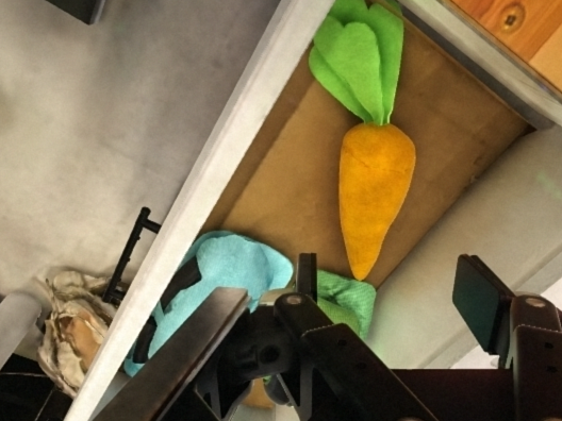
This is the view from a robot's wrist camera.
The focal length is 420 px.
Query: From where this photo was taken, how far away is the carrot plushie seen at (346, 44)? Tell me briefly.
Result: It's about 20.3 cm away.
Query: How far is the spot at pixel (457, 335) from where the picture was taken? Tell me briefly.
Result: Its depth is about 22.1 cm.
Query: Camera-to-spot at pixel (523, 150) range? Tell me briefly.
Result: About 24.7 cm.
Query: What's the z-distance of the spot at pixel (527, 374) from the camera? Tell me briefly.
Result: Approximately 8.0 cm.
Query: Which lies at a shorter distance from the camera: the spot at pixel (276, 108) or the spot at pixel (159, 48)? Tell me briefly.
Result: The spot at pixel (276, 108) is closer.
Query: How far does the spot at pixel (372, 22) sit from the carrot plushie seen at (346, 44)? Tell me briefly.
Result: Looks like 1.6 cm.
